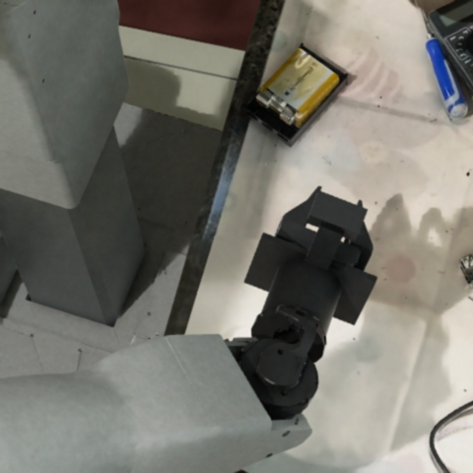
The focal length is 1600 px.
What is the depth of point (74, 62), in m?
1.515
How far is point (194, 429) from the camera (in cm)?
114.1
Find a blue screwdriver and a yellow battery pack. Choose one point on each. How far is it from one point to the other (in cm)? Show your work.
Blue screwdriver: pixel (435, 51), depth ≈ 160.2 cm
Yellow battery pack: pixel (309, 75), depth ≈ 158.1 cm
Gap across the image ≈ 12.8 cm
Depth gap = 160.2 - 158.1 = 2.1 cm
Straight-line distance = √(gap across the image² + depth gap²) = √(12.8² + 2.1²) = 13.0 cm
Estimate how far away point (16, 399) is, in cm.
107.7
